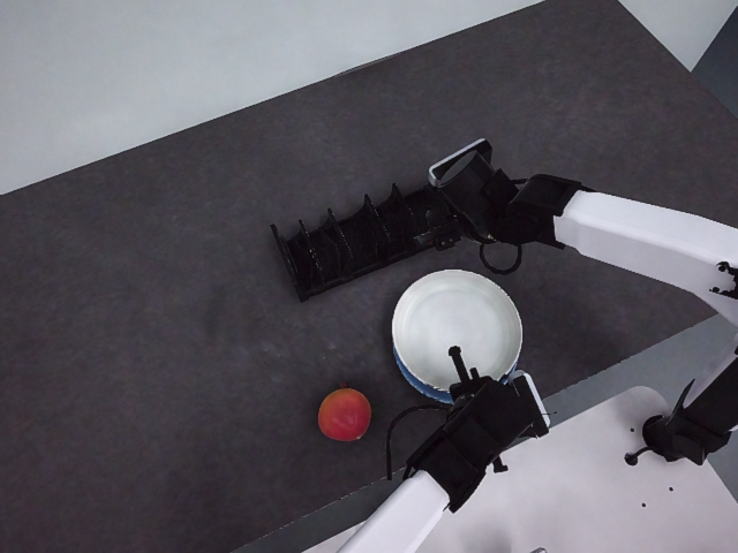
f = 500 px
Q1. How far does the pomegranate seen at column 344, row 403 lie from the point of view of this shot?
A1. 71.6 cm

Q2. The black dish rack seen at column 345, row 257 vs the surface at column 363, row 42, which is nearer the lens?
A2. the black dish rack seen at column 345, row 257

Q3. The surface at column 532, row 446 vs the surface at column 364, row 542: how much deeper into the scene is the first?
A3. 37.1 cm

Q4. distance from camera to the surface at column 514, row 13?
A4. 114.4 cm

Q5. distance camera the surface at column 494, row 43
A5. 110.6 cm

